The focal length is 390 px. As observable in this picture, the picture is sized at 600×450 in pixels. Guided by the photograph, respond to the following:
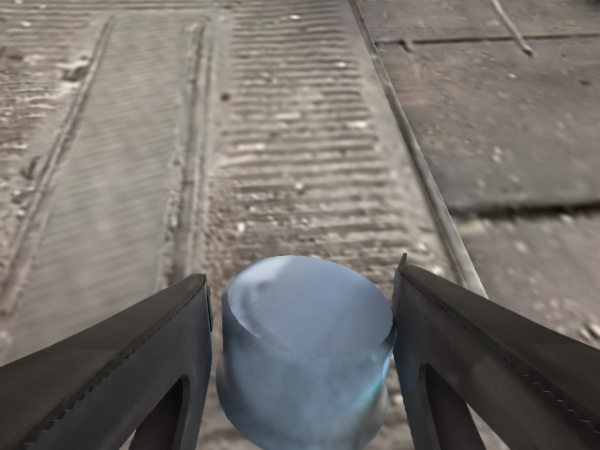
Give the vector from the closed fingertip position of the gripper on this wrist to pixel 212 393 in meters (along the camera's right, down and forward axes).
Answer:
(-0.025, 0.034, 0.035)

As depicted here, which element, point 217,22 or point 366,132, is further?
point 217,22

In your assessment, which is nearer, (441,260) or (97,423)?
(97,423)

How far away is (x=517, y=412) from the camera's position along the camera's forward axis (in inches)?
1.37

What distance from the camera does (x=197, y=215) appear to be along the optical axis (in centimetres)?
15.1

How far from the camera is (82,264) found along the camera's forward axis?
13.6 cm

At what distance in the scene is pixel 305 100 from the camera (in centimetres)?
19.6

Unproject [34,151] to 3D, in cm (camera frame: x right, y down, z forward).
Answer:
(-11.5, -3.2, 17.0)

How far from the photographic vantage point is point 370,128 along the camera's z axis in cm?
18.4

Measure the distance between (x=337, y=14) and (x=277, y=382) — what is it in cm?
25.2

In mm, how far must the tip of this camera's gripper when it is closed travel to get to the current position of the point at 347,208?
82

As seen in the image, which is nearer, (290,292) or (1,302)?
(290,292)

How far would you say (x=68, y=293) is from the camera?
12.9 cm

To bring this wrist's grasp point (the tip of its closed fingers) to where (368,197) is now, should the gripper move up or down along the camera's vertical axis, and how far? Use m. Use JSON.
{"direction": "up", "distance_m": 0.025}

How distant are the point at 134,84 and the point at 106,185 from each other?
70 millimetres

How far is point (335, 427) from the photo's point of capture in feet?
0.207

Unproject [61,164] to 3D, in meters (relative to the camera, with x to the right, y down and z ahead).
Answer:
(-0.101, -0.025, 0.166)

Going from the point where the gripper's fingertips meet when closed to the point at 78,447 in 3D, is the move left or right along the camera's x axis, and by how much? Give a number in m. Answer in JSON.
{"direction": "left", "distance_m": 0.018}

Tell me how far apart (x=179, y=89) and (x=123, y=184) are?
67 millimetres

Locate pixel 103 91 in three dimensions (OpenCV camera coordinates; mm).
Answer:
(-99, -67, 197)

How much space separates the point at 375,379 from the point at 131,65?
0.213 meters

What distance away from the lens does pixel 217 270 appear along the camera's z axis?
13.6 cm

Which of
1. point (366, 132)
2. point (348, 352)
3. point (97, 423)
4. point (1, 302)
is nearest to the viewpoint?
point (97, 423)

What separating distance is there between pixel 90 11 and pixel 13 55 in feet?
0.192

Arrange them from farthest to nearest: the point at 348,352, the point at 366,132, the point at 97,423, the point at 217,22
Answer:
1. the point at 217,22
2. the point at 366,132
3. the point at 348,352
4. the point at 97,423

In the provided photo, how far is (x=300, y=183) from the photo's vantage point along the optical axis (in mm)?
162

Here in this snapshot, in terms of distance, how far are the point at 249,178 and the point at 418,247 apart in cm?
7.2
